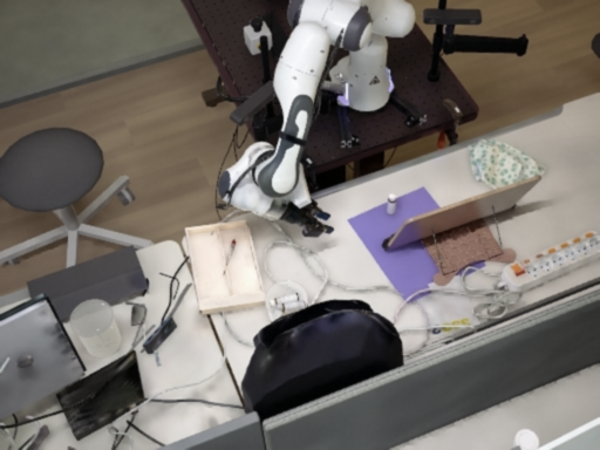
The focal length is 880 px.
Tell me the distance from the viewpoint to pixel (82,200).
Answer:
roughly 3.54 m
Estimate the distance from the camera to the wooden board at (456,225).
Answer:
roughly 2.50 m
what depth is pixel (428,191) at
Answer:
roughly 2.60 m
